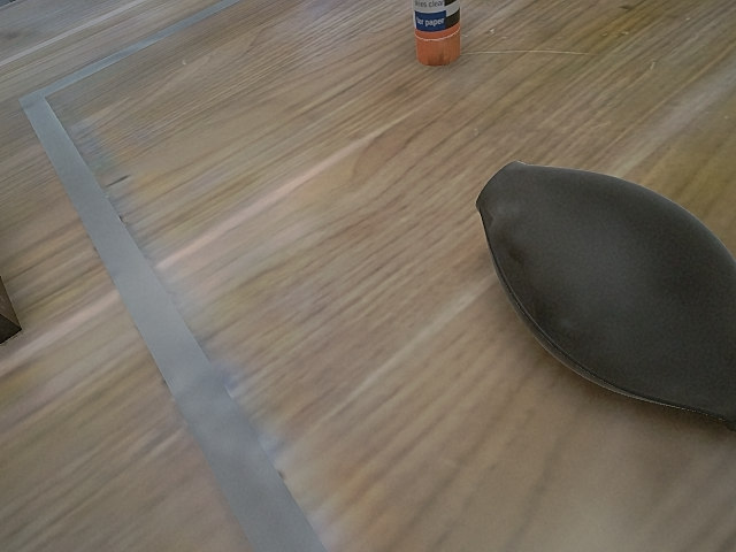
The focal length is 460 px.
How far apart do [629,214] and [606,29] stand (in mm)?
210

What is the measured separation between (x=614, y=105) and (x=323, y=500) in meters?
0.22

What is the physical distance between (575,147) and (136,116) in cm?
26.3

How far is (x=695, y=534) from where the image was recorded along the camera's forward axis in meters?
0.12

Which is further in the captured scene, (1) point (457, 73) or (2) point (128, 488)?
(1) point (457, 73)

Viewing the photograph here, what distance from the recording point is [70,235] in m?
0.23

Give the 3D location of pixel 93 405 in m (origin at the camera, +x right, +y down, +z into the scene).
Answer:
(-0.101, 0.048, 0.170)

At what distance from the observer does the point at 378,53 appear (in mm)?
293

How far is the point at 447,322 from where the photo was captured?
6.50 inches

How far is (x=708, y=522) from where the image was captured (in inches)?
4.59

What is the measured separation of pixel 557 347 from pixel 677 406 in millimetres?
32

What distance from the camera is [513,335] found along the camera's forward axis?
0.16 metres

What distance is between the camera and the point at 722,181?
0.598 feet

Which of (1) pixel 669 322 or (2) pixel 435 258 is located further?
(2) pixel 435 258

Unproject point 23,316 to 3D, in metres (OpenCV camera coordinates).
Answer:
(-0.153, 0.018, 0.205)

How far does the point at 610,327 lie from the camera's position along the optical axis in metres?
0.11

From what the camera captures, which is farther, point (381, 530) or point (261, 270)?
point (261, 270)
